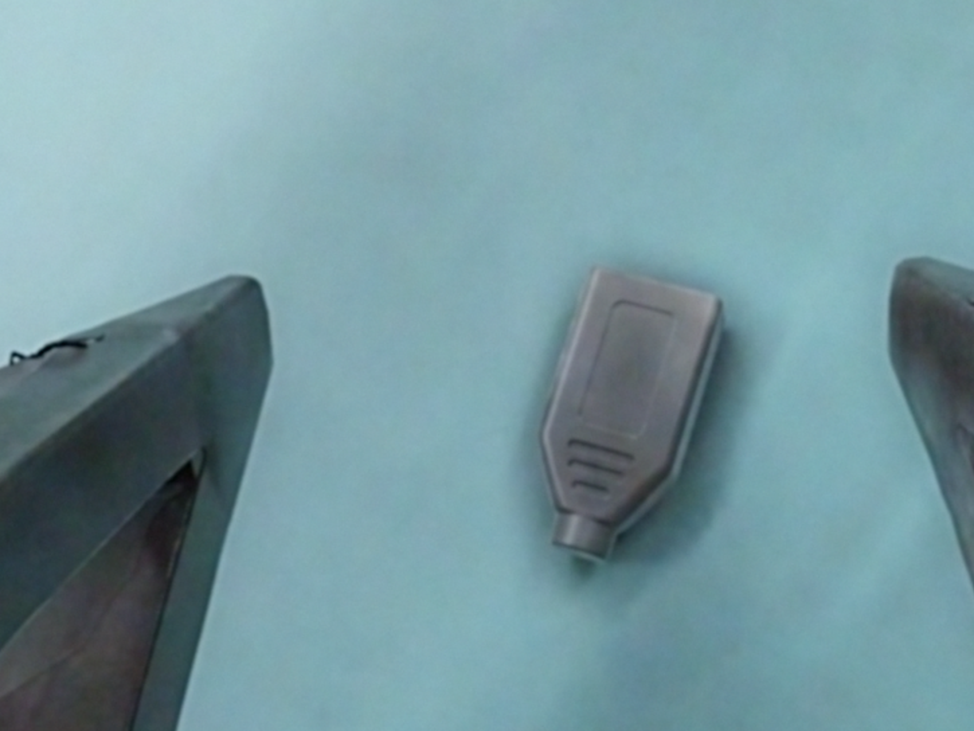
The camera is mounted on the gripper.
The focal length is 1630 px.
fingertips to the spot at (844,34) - 8 cm
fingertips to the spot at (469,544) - 5 cm
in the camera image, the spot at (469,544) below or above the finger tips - below
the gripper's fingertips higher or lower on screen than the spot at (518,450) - higher
